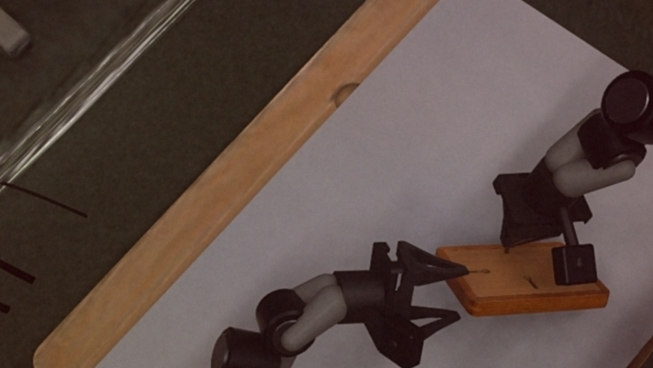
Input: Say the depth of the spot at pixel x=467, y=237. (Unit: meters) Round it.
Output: 1.2 m
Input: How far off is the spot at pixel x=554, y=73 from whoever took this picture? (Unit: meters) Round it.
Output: 1.3 m
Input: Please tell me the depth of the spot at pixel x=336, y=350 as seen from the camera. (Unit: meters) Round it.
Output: 1.2 m
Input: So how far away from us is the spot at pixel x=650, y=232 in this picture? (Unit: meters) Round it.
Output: 1.2 m
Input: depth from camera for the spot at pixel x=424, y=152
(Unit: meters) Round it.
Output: 1.3 m
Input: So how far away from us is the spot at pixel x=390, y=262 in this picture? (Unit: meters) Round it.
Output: 1.0 m
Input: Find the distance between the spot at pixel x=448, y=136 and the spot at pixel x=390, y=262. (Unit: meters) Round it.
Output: 0.3 m
